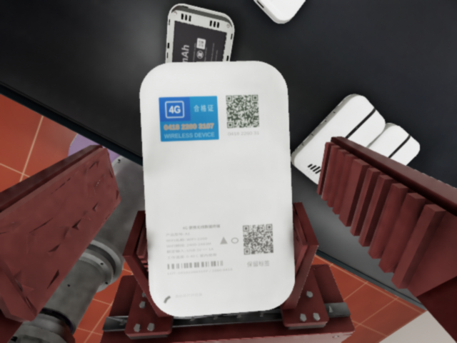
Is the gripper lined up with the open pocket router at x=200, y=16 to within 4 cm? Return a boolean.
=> False
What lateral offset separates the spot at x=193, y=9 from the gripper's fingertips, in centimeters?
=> Left 2.0 cm.
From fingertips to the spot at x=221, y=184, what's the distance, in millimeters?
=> 12 mm.
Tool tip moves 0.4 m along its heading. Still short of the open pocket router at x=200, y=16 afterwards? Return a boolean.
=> False
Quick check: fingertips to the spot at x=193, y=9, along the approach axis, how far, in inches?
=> 6.6 in.
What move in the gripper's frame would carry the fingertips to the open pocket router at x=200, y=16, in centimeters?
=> Left 1.4 cm / up 7.8 cm / forward 16.7 cm.
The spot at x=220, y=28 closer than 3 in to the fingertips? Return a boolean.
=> False
